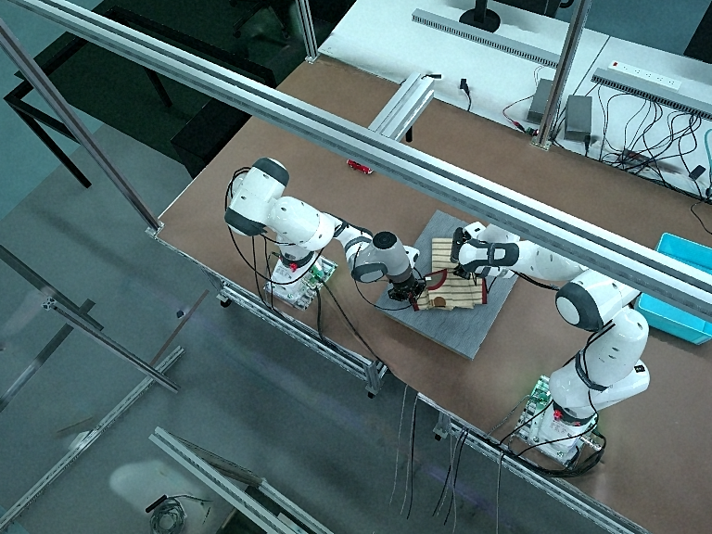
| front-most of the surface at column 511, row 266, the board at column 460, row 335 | surface at column 511, row 266 |
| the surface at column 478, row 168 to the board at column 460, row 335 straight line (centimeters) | 78 |
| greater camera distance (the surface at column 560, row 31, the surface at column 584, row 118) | surface at column 560, row 31 |
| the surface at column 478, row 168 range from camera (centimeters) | 218 |
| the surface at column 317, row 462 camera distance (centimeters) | 242 |
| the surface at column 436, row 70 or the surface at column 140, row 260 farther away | surface at column 140, row 260 |
